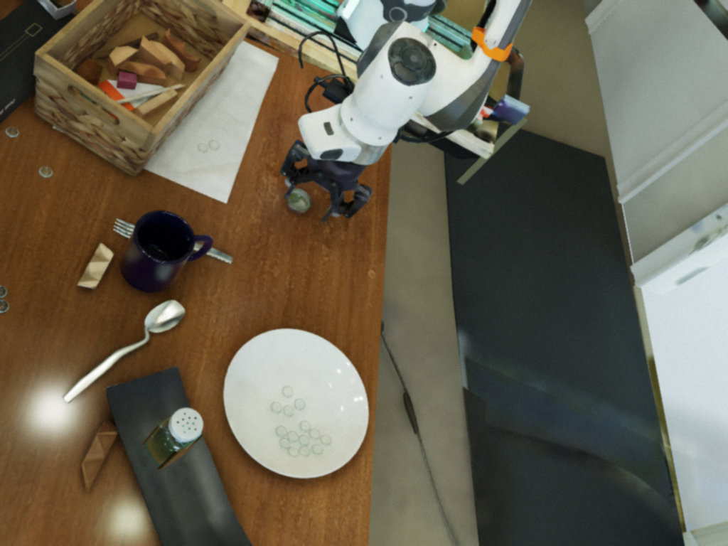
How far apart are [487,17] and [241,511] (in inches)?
29.57

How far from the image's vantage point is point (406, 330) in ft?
7.705

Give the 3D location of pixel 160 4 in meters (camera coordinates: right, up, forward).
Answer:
(-0.336, 0.443, 1.362)

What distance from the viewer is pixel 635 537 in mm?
2373

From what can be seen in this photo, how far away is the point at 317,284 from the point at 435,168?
4.833ft

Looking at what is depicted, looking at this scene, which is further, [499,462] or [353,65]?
[499,462]

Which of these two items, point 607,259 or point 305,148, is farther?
point 607,259

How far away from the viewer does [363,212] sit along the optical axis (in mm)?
1418

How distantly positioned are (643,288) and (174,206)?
206.5 cm

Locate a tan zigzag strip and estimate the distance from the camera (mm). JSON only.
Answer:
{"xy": [96, 264], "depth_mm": 1130}

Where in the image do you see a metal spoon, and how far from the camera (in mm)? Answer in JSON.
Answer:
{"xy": [169, 311], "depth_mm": 1162}

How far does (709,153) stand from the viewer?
271.4cm

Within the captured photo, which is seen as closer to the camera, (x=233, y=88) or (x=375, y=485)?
(x=233, y=88)

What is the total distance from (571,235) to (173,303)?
1.947 metres

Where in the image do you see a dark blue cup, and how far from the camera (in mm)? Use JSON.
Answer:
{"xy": [163, 254], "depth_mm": 1200}

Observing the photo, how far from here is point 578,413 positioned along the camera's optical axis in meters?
2.487

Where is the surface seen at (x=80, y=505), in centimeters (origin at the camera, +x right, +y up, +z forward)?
(-34.2, -28.1, 99.8)

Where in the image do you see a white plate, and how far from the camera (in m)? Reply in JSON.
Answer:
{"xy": [269, 360], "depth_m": 1.188}

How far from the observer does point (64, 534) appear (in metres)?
0.975

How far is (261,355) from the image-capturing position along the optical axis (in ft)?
3.872

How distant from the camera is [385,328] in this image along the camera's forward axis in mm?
2321
